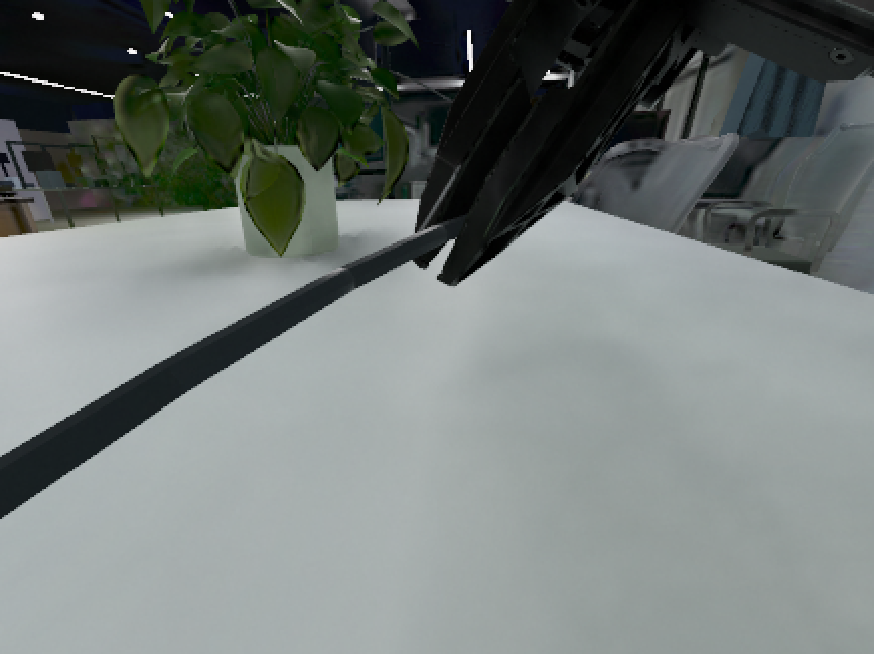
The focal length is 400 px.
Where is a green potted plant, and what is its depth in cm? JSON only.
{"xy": [305, 216], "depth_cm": 48.1}
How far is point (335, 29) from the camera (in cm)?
47.3
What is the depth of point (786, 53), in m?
0.080
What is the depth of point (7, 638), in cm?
8.7
